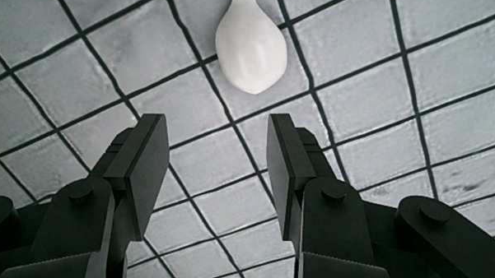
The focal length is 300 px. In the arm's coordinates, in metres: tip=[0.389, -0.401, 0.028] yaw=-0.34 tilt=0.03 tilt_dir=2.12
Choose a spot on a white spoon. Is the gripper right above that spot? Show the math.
White spoon: pixel (259, 41)
Where the gripper would land: (224, 85)
Offset right in the image ≈ 0.018 m
Offset up in the image ≈ 0.025 m
Image right, in the arm's axes = (cos(yaw), sin(yaw)) = (cos(-0.34), sin(-0.34)) = (0.943, -0.333)
Image up, in the arm's axes = (-sin(yaw), cos(yaw)) = (0.333, 0.943)
Move = offset right * image right + offset up * image up = 0.018 * (0.943, -0.333) + 0.025 * (0.333, 0.943) = (0.025, 0.018) m
Target = tip + move = (0.389, -0.401) + (0.025, 0.018) = (0.414, -0.383) m
Length of the move = sqrt(0.025^2 + 0.018^2) = 0.031 m
Lined up (within 0.02 m)? 0.031 >= 0.02, so no
